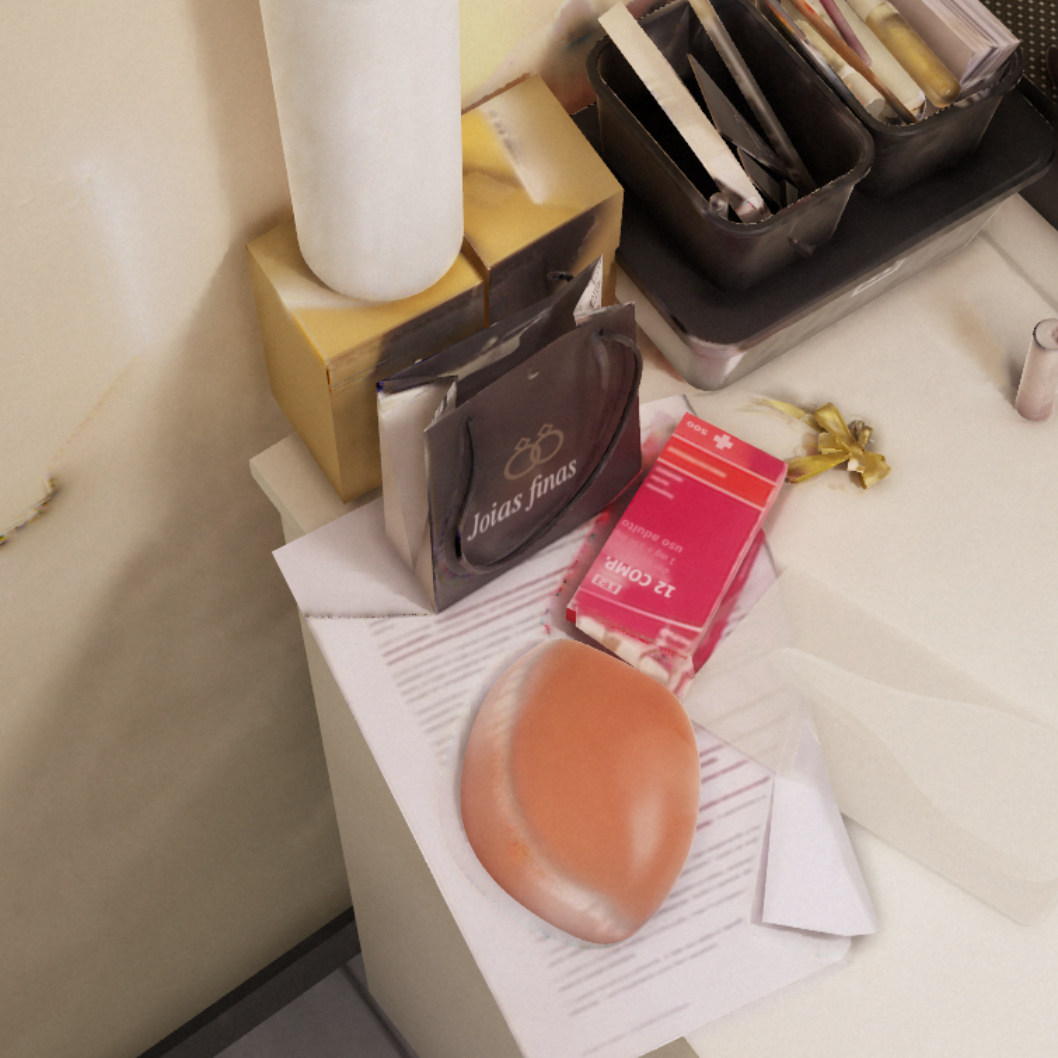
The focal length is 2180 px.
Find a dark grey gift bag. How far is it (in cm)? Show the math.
Position in the image: (558, 404)
Edges: (384, 514), (639, 350)
Apparent size = sqrt((639 - 384)^2 + (514 - 350)^2) = 303 px
True size: about 14.0 cm
Depth = focal length * true size / apparent size = 2180 * 14.0 / 303 = 100.7 cm
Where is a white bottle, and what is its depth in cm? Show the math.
Position in the image: (370, 53)
Edges: (281, 142), (460, 138)
Apparent size = sqrt((460 - 281)^2 + (142 - 138)^2) = 179 px
True size: about 7.2 cm
Depth = focal length * true size / apparent size = 2180 * 7.2 / 179 = 87.7 cm
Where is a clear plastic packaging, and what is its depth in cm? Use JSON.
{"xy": [1036, 800], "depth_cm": 98.1}
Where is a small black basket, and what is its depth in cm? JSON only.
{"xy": [705, 234], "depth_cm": 98.5}
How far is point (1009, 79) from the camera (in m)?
1.007
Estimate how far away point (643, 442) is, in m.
1.068
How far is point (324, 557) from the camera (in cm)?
102.7
